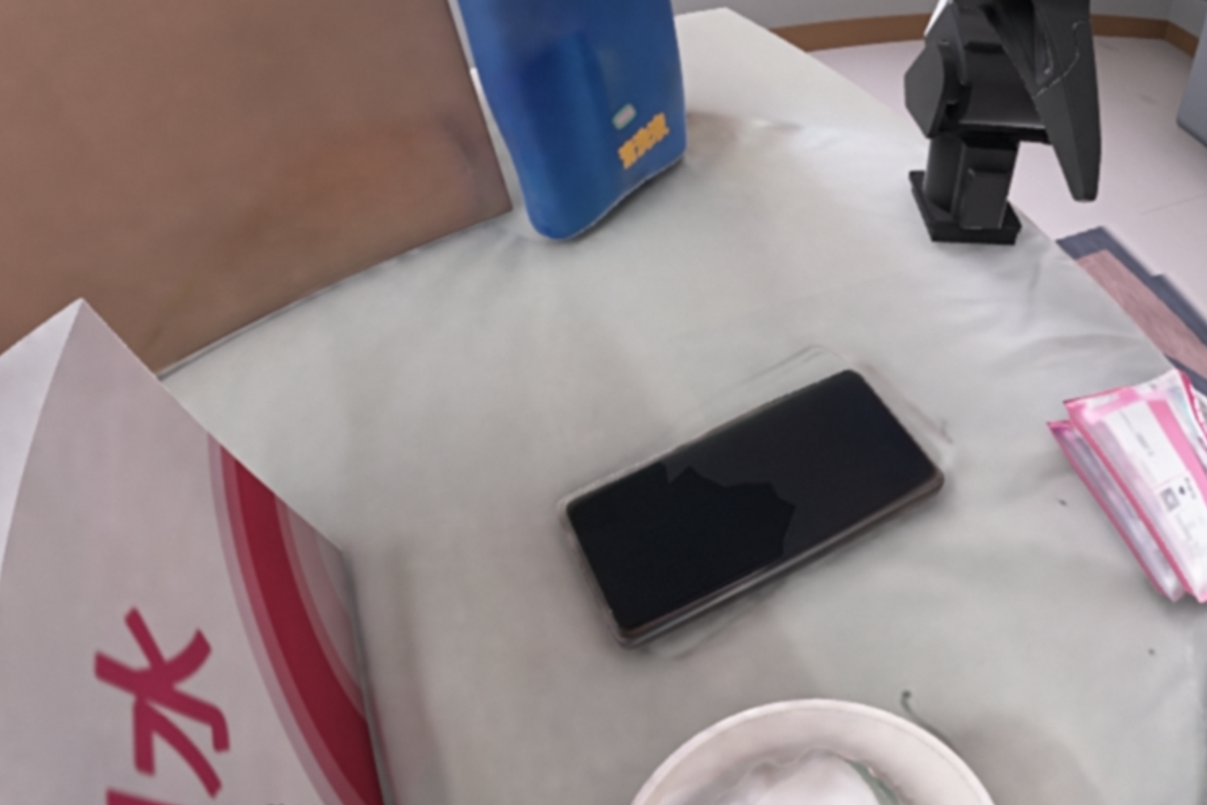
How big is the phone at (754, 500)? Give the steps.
Real size ≈ 16.2 cm
Edge pixels: (585, 580), (908, 428)
Size in pixels = √((908 − 585)² + (580 − 428)²) = 357 px
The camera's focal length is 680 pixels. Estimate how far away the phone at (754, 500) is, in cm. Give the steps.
Distance from the camera = focal length × real size ÷ size in pixels = 680 × 16.2 ÷ 357 = 30.9 cm
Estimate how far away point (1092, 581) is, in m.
0.259
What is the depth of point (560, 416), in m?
0.349
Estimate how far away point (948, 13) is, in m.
0.266
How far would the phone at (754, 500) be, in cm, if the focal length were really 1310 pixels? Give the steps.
Distance from the camera = focal length × real size ÷ size in pixels = 1310 × 16.2 ÷ 357 = 59.4 cm
